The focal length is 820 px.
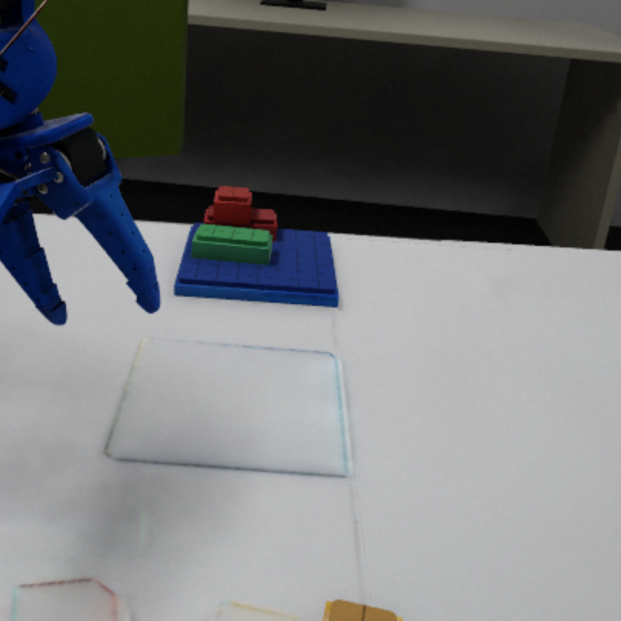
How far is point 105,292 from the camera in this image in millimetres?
629

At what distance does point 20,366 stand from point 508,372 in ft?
1.070

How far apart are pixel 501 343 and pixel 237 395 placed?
0.699 feet

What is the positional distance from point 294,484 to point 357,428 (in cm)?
6.9

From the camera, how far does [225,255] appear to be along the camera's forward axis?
2.185ft

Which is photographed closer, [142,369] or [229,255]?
[142,369]

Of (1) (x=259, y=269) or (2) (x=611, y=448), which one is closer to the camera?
(2) (x=611, y=448)

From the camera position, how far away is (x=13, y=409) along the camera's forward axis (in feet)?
1.581

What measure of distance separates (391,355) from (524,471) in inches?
5.35

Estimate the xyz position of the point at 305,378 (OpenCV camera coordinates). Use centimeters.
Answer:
(-0.4, 4.4, 54.5)

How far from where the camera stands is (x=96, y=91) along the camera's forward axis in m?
1.347

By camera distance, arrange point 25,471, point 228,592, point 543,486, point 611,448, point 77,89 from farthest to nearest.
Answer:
point 77,89, point 611,448, point 543,486, point 25,471, point 228,592

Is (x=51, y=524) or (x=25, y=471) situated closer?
(x=51, y=524)

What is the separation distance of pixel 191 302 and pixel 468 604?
32.3 cm

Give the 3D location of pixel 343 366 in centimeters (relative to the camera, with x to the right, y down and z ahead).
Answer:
(2.2, 3.8, 56.4)

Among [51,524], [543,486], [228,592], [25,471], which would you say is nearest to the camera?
[228,592]

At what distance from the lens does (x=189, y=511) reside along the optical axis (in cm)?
42.1

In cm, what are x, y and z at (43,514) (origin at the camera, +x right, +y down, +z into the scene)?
(-13.1, 10.0, 40.8)

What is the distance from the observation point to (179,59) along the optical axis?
4.553 ft

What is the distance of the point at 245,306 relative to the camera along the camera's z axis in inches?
24.83

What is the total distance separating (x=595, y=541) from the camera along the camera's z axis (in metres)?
0.433

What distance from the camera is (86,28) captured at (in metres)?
1.295

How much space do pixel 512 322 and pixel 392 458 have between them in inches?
8.65
